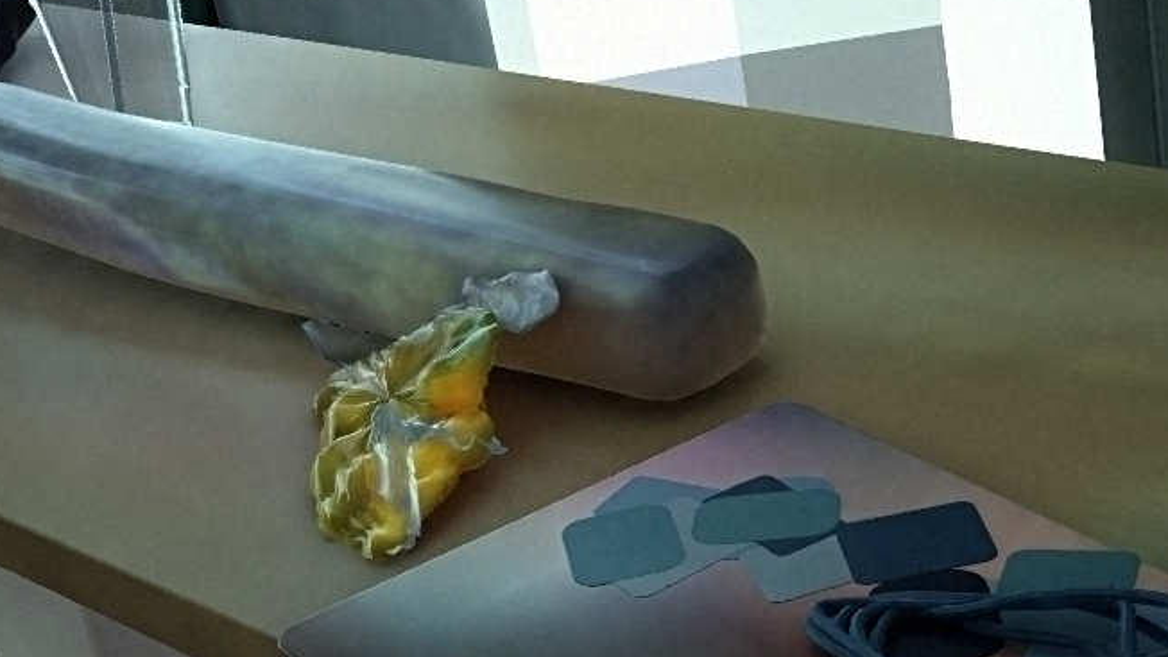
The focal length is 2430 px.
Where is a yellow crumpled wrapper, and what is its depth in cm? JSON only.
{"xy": [400, 428], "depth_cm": 88.9}
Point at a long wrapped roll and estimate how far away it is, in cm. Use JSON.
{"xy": [479, 244], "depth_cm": 97.0}
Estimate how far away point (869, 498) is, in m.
0.813
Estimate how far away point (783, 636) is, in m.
0.746
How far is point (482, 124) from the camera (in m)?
1.292
